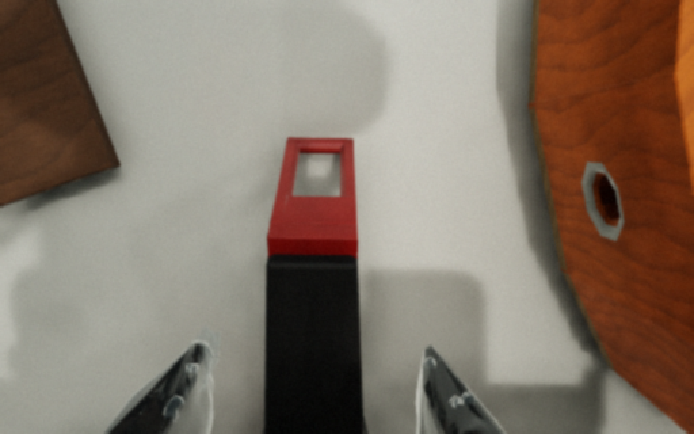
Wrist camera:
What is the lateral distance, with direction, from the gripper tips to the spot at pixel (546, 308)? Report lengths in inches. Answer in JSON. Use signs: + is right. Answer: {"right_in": 2.3}
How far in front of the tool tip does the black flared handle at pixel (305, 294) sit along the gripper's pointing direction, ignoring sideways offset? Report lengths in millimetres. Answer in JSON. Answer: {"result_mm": 5}
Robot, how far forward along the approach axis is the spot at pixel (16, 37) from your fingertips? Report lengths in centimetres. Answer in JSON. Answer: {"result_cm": 5.6}
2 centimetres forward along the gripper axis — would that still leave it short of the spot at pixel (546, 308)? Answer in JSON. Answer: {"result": true}
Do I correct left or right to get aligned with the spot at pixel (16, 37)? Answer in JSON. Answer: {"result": "left"}
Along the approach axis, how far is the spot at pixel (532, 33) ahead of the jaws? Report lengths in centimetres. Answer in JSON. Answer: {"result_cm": 6.1}
